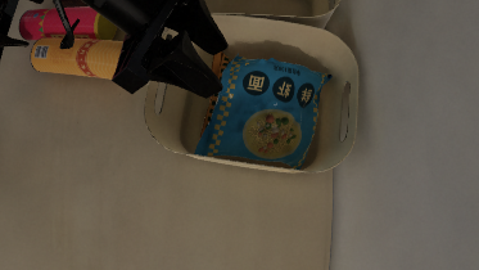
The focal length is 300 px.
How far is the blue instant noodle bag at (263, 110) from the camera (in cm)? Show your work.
True size ≈ 12.9 cm
Endpoints: (249, 159), (279, 61)
Size in pixels = sqrt((279 - 249)^2 + (159 - 61)^2) = 102 px
Depth = focal length * true size / size in pixels = 300 * 12.9 / 102 = 37.9 cm
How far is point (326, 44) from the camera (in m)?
0.34
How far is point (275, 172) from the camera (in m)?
0.45
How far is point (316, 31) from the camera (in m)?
0.32
